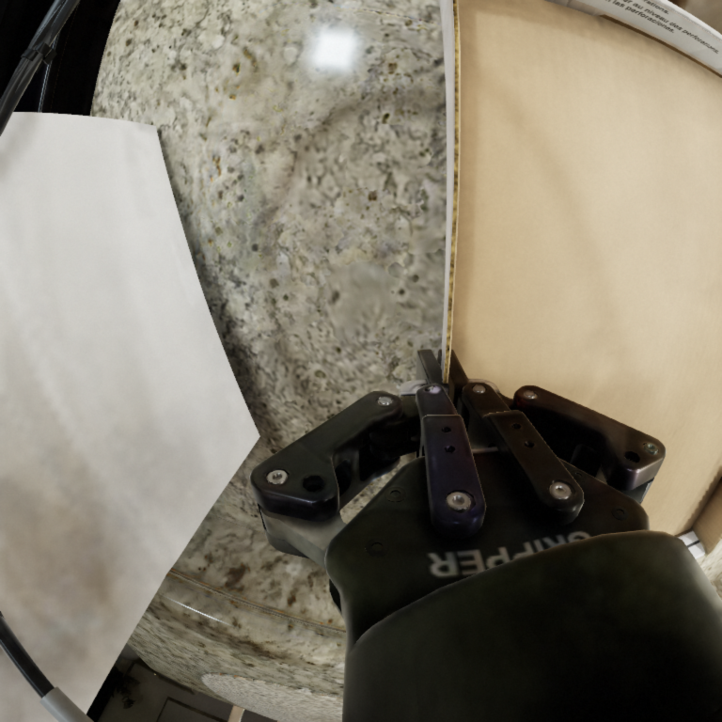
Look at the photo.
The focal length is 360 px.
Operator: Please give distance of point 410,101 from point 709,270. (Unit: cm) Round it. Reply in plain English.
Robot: Somewhere around 21cm.
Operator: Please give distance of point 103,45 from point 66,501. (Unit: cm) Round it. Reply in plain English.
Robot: Somewhere around 164cm.
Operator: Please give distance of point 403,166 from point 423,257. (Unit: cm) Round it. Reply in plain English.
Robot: Somewhere around 5cm.
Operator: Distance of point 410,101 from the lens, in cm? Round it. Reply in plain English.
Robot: Somewhere near 16cm.
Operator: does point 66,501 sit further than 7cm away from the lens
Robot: yep
